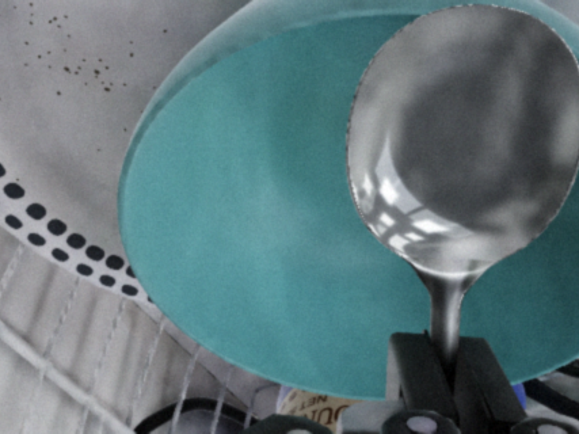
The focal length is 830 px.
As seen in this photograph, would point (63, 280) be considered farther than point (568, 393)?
No

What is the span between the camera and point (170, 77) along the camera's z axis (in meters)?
0.23

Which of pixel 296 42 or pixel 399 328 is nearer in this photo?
pixel 296 42

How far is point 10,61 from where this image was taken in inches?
11.91

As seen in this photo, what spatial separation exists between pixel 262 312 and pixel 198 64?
0.13 m

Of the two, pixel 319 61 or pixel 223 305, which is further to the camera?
pixel 223 305

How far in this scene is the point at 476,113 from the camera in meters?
0.15

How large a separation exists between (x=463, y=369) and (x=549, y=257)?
0.17m

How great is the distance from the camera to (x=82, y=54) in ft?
0.99

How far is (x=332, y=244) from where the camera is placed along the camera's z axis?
341mm

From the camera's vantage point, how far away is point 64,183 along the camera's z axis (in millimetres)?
340

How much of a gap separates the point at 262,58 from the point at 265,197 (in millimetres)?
62

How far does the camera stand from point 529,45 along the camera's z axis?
141 mm

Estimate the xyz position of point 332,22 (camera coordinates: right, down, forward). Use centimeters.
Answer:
(1.5, -6.5, 27.9)

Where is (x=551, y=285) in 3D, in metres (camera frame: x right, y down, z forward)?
(0.096, 0.025, 0.308)

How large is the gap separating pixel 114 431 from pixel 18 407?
0.07m

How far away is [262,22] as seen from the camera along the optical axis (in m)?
0.21
